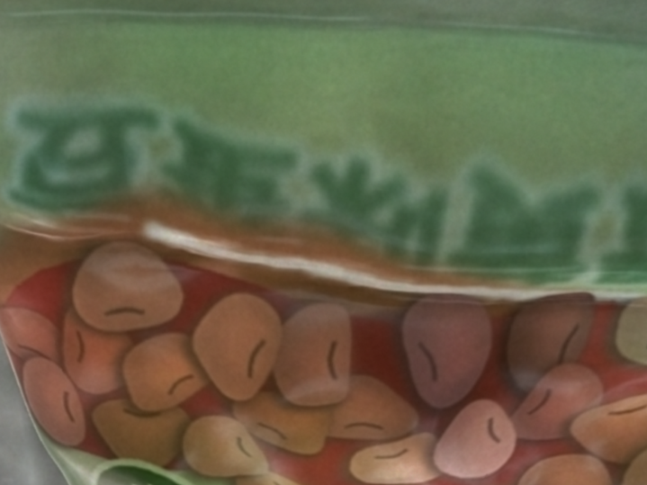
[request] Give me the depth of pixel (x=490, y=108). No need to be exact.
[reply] 10cm.
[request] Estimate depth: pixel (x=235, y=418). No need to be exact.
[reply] 11cm.
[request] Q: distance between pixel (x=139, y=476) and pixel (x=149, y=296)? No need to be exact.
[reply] 2cm.
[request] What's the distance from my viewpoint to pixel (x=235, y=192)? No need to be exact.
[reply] 10cm.
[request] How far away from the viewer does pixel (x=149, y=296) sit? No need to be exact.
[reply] 10cm.
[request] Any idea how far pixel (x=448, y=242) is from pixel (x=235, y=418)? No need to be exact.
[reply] 3cm.
